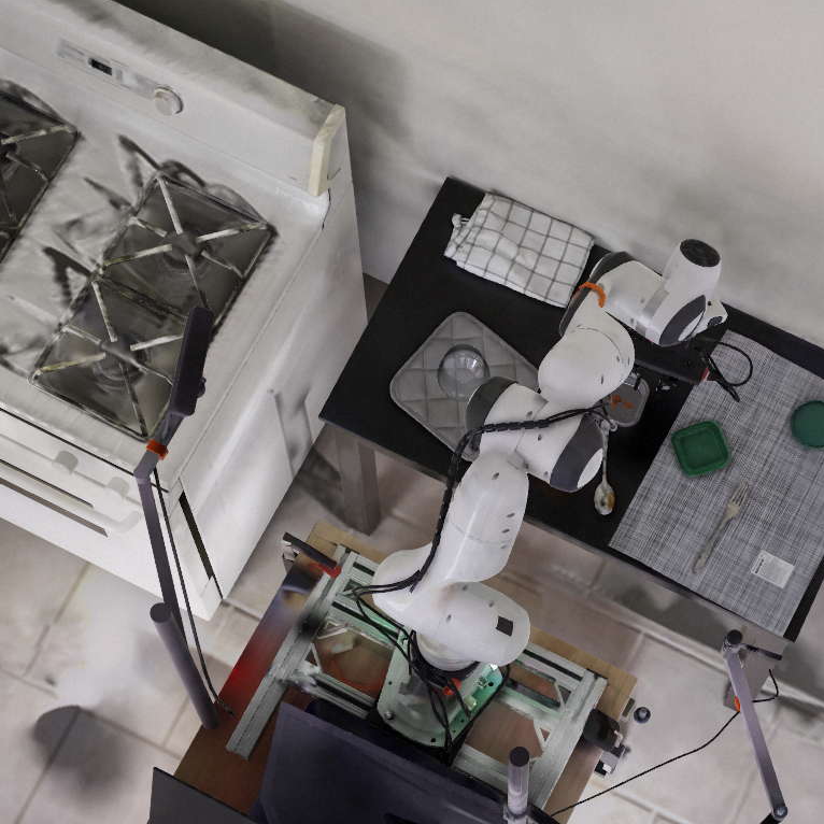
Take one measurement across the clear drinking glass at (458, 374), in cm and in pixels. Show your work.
Physical span ~ 9.4 cm
Opposite edges: (443, 392), (480, 351)
Span in pixels = sqrt((480 - 443)**2 + (392 - 351)**2) = 55 px
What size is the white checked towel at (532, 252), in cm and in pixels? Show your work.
Physical span ~ 25.2 cm
Opposite edges: (451, 219), (581, 273)
Span in pixels = sqrt((581 - 451)**2 + (273 - 219)**2) = 141 px
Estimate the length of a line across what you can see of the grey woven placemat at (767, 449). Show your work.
Physical span ~ 44.4 cm
Opposite edges: (694, 591), (809, 371)
Span in pixels = sqrt((809 - 694)**2 + (591 - 371)**2) = 248 px
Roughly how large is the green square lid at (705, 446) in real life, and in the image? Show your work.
Physical span ~ 8.8 cm
Opposite edges: (677, 457), (724, 440)
Span in pixels = sqrt((724 - 677)**2 + (457 - 440)**2) = 50 px
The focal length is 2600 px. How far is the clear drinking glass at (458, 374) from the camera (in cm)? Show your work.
Depth = focal length * physical span / span in pixels = 2600 * 9.4 / 55 = 444.4 cm
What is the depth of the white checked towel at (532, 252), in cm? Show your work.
Depth = focal length * physical span / span in pixels = 2600 * 25.2 / 141 = 464.7 cm
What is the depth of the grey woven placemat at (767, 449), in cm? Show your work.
Depth = focal length * physical span / span in pixels = 2600 * 44.4 / 248 = 465.5 cm
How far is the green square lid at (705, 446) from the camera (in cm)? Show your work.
Depth = focal length * physical span / span in pixels = 2600 * 8.8 / 50 = 457.6 cm
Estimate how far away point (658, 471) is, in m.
4.466
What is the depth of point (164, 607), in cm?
358.1
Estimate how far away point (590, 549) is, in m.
4.489
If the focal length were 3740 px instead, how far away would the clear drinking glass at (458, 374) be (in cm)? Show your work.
Depth = focal length * physical span / span in pixels = 3740 * 9.4 / 55 = 639.2 cm
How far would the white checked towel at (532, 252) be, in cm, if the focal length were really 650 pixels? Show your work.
Depth = focal length * physical span / span in pixels = 650 * 25.2 / 141 = 116.2 cm
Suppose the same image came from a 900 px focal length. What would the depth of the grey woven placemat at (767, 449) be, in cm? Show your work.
Depth = focal length * physical span / span in pixels = 900 * 44.4 / 248 = 161.1 cm
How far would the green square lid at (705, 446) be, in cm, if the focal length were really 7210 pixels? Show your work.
Depth = focal length * physical span / span in pixels = 7210 * 8.8 / 50 = 1269.0 cm
